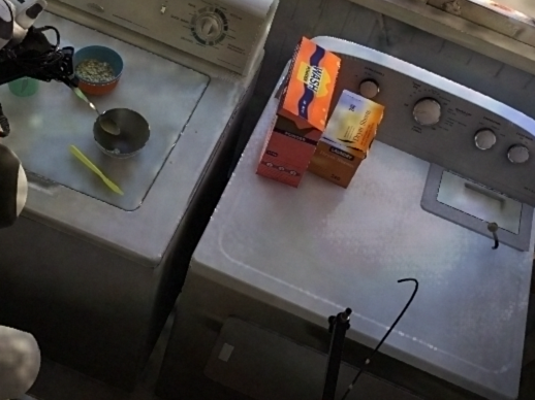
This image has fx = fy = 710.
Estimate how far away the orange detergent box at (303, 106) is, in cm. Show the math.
Physical size ≈ 32.0 cm
Edges: (278, 181), (323, 48)
Size in the image = √((323 - 278)² + (181 - 48)²) = 140 px
Distance = focal length · physical size / size in the image = 710 · 32.0 / 140 = 162.3 cm
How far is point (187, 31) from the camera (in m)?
1.759
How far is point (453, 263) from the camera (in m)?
1.602
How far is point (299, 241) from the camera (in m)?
1.545
